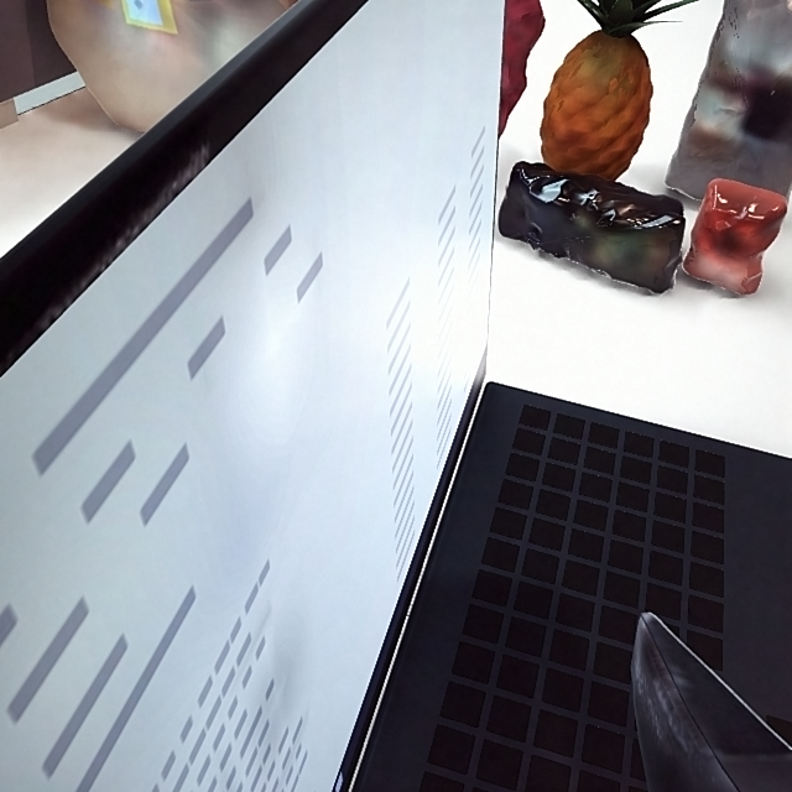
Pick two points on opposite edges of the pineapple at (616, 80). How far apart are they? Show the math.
Physical size ≈ 6.7 cm
Edge pixels: (563, 59), (653, 95)
Size in the image = √((653 − 563)² + (95 − 59)²) = 97 px
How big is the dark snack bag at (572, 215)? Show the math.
Physical size ≈ 12.2 cm
Edge pixels: (505, 194), (682, 251)
Size in the image = √((682 − 505)² + (251 − 194)²) = 186 px
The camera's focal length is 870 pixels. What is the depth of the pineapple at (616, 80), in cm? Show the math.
Depth = focal length × physical size / size in the image = 870 × 6.7 / 97 = 60.1 cm
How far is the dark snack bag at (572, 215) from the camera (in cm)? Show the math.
Depth = focal length × physical size / size in the image = 870 × 12.2 / 186 = 57.1 cm
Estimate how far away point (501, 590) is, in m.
0.37
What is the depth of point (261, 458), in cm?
17.1
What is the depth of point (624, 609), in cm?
37.1
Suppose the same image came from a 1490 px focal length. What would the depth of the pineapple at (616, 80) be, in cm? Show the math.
Depth = focal length × physical size / size in the image = 1490 × 6.7 / 97 = 102.9 cm
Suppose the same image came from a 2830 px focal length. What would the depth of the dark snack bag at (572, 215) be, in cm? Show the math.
Depth = focal length × physical size / size in the image = 2830 × 12.2 / 186 = 185.6 cm
